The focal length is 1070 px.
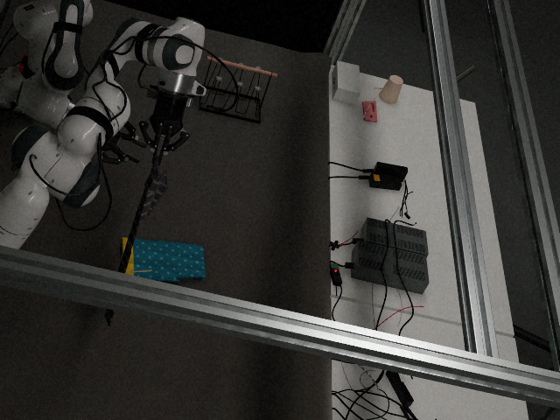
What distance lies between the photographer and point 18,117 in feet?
11.26

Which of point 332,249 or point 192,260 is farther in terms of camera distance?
point 332,249

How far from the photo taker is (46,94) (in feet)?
9.21

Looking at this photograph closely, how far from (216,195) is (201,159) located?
0.545 feet

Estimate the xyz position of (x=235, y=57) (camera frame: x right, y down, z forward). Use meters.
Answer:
(-0.166, -0.573, 4.009)

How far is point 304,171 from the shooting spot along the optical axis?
3.66 m

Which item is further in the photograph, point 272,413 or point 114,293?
point 272,413

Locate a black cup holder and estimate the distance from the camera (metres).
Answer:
[268,73], 3.691 metres

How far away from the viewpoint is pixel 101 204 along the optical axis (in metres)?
3.27

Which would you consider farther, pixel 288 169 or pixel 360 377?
pixel 288 169

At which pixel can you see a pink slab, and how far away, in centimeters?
[373,115], 400.1 centimeters

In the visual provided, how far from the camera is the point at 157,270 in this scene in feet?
10.26

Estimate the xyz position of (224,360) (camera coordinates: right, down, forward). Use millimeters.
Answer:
(-155, 420, 2991)

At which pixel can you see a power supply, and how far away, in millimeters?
[411,241], 3498 millimeters

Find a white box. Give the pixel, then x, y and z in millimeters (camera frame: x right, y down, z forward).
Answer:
[340, 92], at (226, -438, 3981)

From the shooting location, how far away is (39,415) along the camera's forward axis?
2696 mm

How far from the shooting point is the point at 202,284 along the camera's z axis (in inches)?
124.56

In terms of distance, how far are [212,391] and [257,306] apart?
138.1 cm

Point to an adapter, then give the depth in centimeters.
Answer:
(384, 170), 374.5 centimeters

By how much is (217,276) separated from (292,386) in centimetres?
42.2

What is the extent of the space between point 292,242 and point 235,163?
1.224 ft

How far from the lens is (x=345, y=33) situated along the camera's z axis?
407.7 centimetres
